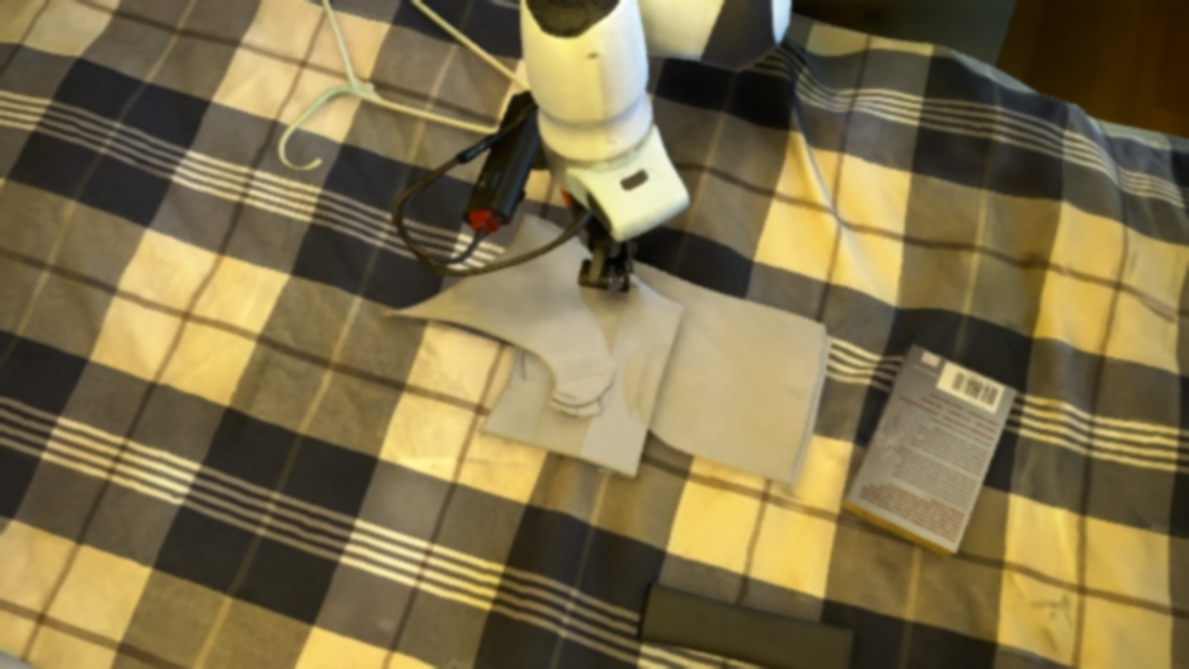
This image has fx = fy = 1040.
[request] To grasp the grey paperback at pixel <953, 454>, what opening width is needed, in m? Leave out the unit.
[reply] 0.107
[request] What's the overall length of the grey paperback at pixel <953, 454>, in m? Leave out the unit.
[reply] 0.174
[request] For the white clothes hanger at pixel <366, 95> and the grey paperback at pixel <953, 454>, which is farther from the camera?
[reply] white clothes hanger
